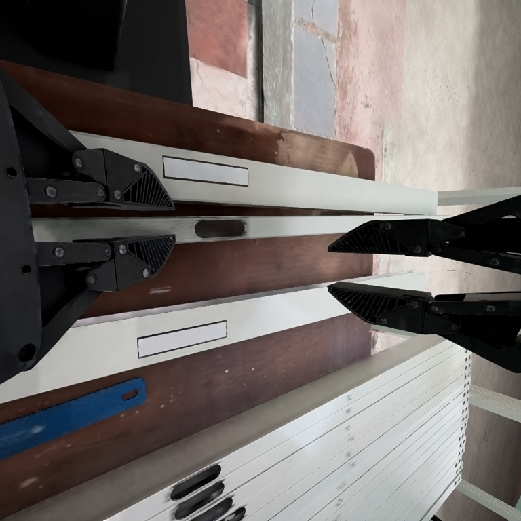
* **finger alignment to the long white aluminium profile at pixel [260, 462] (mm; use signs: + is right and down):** (71, 224)
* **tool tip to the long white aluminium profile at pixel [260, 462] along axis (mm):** 36
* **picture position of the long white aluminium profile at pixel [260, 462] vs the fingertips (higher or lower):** lower
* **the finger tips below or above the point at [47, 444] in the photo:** above
